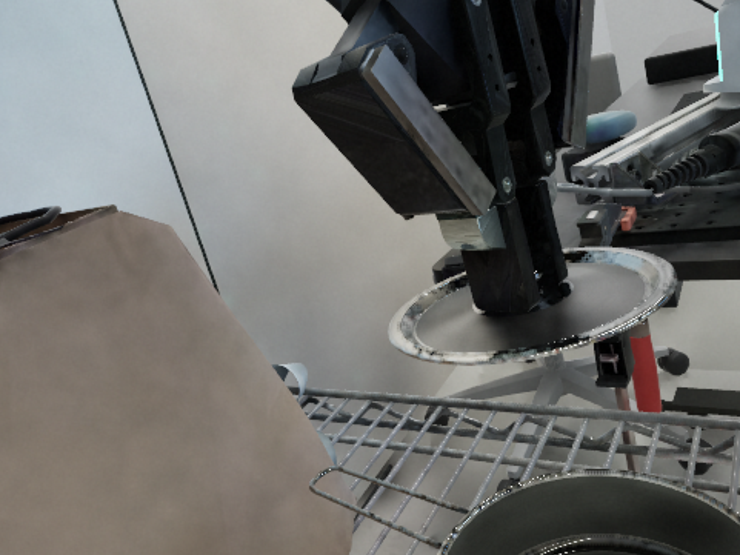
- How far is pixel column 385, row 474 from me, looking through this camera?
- Approx. 5.2 feet.
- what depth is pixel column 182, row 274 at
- Approx. 1.2 feet.
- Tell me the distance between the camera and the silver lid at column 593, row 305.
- Approx. 0.7 feet.
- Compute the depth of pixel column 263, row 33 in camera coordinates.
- Approx. 4.4 feet.
